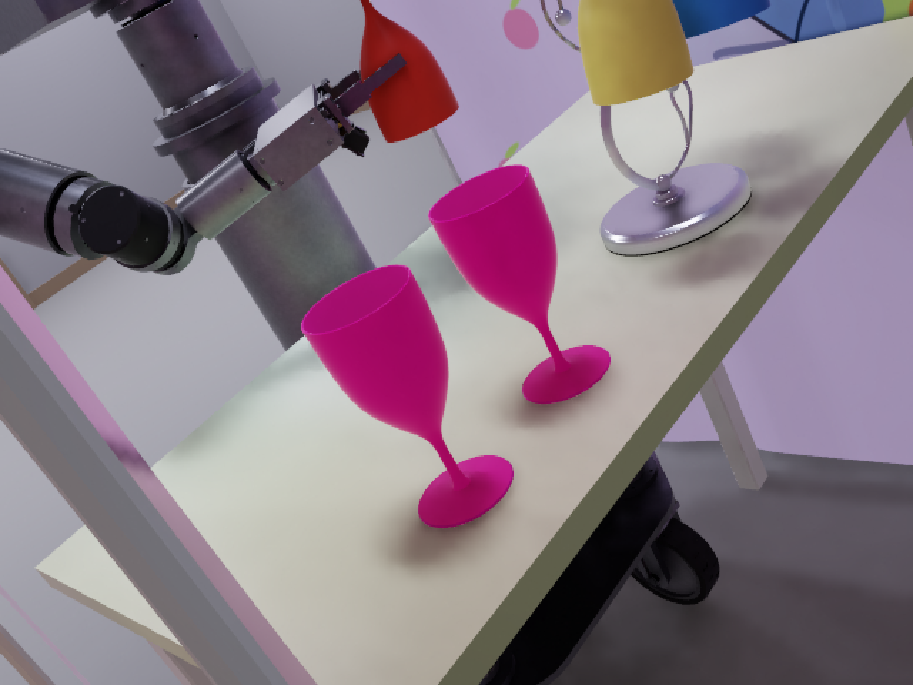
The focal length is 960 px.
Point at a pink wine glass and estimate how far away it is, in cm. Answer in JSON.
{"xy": [368, 330], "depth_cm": 59.1}
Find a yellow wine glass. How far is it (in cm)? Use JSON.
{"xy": [654, 37], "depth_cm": 72.0}
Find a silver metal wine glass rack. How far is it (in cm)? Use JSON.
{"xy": [648, 209], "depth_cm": 92.8}
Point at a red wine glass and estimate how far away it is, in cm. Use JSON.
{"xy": [432, 102], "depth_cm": 92.0}
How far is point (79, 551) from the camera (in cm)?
89.9
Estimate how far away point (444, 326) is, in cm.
95.9
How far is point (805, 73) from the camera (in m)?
1.103
